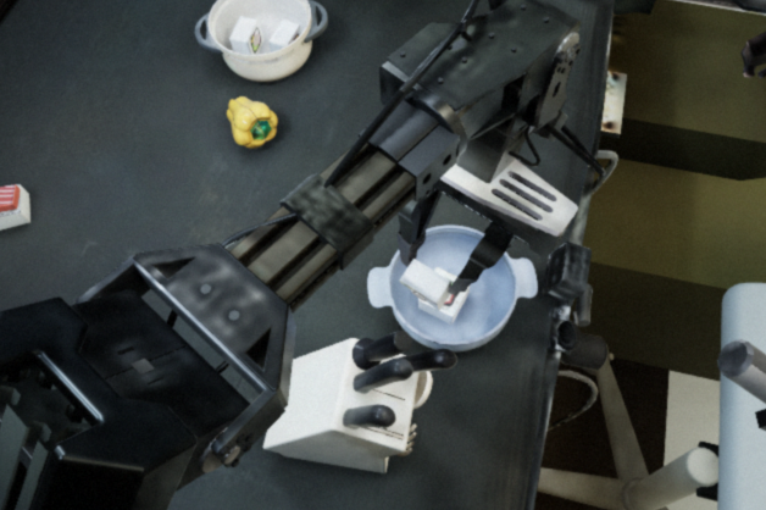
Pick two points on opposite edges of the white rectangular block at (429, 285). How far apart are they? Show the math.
Physical size: about 4.3 cm
Edge pixels: (405, 270), (447, 297)
Apparent size = sqrt((447 - 405)^2 + (297 - 270)^2) = 50 px
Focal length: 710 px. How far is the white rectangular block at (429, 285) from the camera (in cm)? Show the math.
Distance = focal length * physical size / apparent size = 710 * 4.3 / 50 = 61.1 cm
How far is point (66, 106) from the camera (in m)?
0.822
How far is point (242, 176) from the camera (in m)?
0.771
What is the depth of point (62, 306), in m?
0.306
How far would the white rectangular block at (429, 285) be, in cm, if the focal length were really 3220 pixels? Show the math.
Distance = focal length * physical size / apparent size = 3220 * 4.3 / 50 = 276.9 cm
